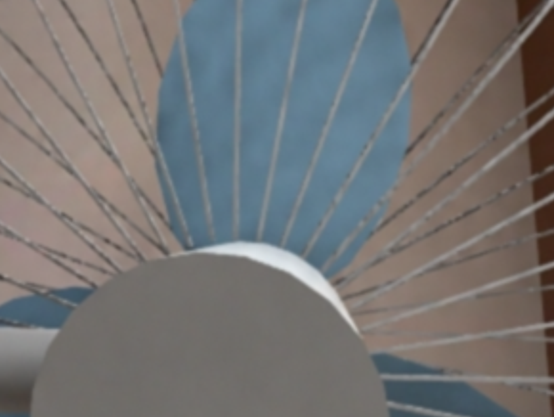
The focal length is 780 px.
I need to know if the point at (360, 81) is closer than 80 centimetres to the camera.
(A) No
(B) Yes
(B) Yes
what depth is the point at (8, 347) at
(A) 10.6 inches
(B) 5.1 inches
(A) 10.6 inches
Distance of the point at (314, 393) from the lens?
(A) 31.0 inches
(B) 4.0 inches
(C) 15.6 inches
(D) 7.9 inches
(D) 7.9 inches
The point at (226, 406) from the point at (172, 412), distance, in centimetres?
1.4 centimetres.
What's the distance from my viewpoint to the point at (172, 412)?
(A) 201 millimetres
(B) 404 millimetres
(A) 201 millimetres
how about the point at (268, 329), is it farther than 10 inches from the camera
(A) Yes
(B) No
(B) No
